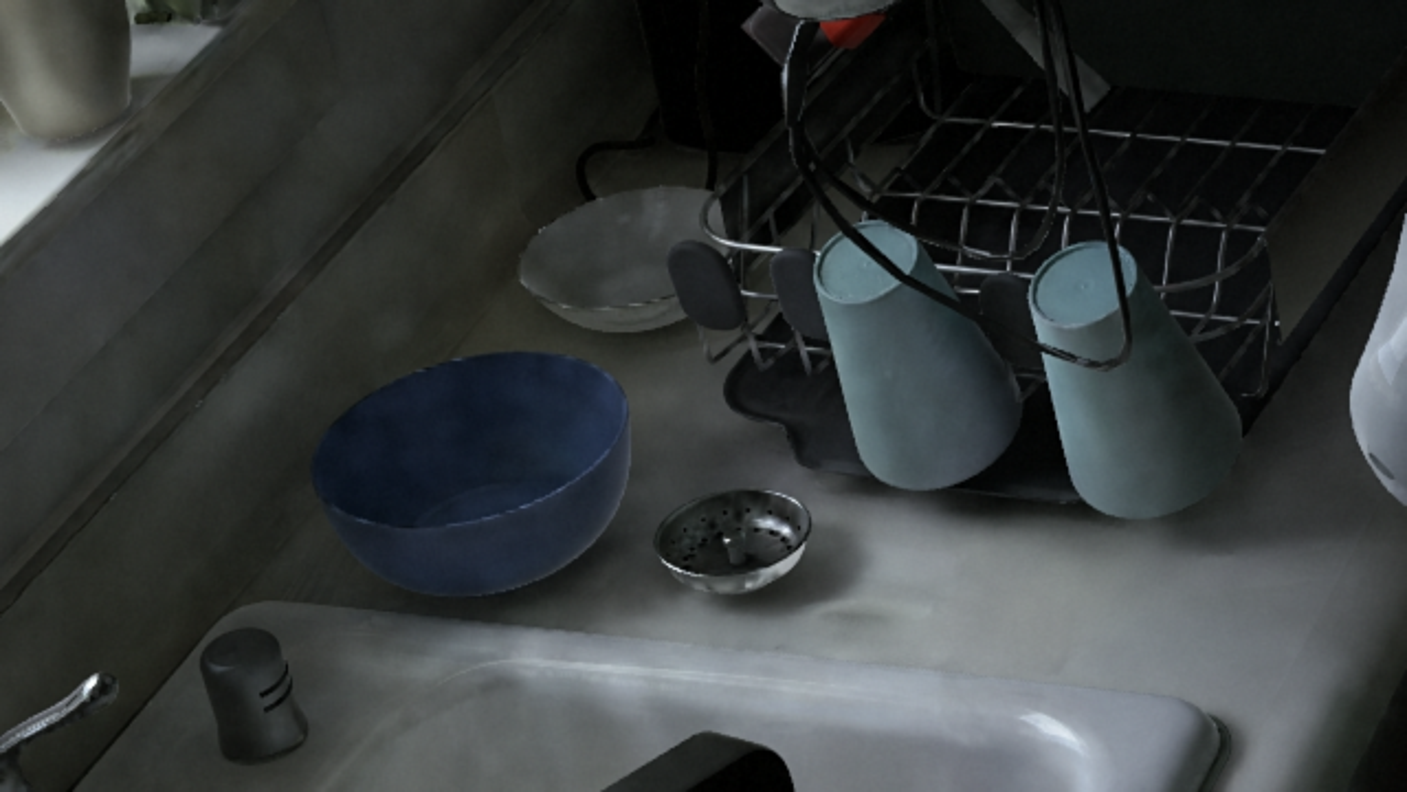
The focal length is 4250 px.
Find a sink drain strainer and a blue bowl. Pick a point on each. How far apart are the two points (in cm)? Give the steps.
Sink drain strainer: pixel (739, 533), depth ≈ 215.7 cm
Blue bowl: pixel (469, 515), depth ≈ 225.9 cm
Gap in the image plane ≈ 14.3 cm
Depth gap = 225.9 − 215.7 = 10.2 cm
Straight-line distance = √(gap in the image plane² + depth gap²) = √(14.3² + 10.2²) = 17.6 cm
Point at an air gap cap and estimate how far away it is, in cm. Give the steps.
Pixel: (242, 742)
Opposite edges: (229, 631), (272, 760)
Size in the image = √((272 − 229)² + (760 − 631)²) = 136 px
Real size ≈ 6.7 cm
Distance = focal length × real size ÷ size in the image = 4250 × 6.7 ÷ 136 = 209.4 cm
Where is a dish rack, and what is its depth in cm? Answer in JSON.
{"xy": [1339, 221], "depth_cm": 219.6}
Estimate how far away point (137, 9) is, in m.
2.246
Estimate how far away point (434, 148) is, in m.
2.434
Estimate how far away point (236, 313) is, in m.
2.298
